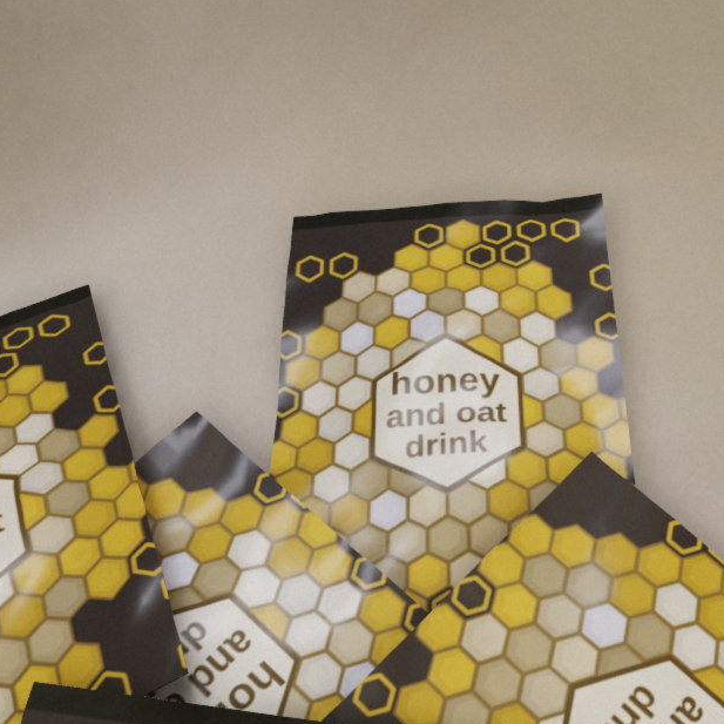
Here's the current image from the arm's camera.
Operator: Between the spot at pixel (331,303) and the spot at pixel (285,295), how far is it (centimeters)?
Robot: 1 centimeter
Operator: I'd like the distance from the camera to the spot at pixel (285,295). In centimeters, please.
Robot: 20 centimeters
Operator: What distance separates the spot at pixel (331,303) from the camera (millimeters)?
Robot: 197 millimeters
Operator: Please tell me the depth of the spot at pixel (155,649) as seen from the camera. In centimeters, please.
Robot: 14 centimeters
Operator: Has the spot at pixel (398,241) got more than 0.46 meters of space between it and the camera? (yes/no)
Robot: no
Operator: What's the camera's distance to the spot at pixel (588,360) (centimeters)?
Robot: 18 centimeters
